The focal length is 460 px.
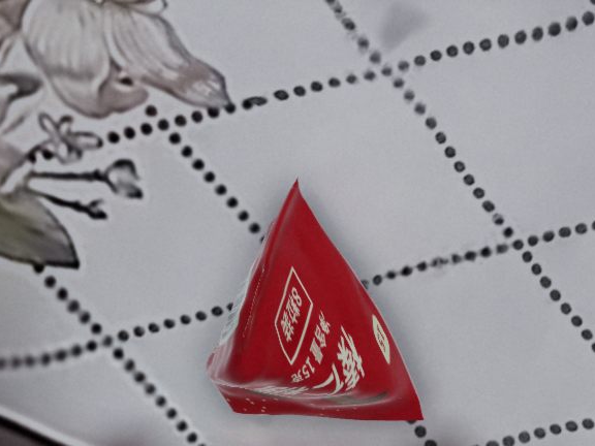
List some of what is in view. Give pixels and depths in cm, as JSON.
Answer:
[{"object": "red triangular snack pack", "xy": [316, 342], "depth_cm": 10.8}]

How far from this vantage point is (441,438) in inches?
5.42

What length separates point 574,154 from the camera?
12.9 cm

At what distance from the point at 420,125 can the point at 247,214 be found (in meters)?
0.057

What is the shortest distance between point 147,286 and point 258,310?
0.188 ft

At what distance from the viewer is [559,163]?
13.0 cm

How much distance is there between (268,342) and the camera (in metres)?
0.099

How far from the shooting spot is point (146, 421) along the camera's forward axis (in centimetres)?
14.8

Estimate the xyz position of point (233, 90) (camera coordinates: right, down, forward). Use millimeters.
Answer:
(-18, -37, 130)

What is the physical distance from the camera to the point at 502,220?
133 mm

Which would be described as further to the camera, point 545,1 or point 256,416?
point 256,416

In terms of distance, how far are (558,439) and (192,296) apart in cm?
11.7

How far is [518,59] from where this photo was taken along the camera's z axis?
127 mm

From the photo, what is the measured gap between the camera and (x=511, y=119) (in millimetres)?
129

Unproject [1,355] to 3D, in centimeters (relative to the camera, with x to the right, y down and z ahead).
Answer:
(-9.0, 4.1, 14.9)

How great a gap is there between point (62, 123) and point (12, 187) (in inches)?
0.96
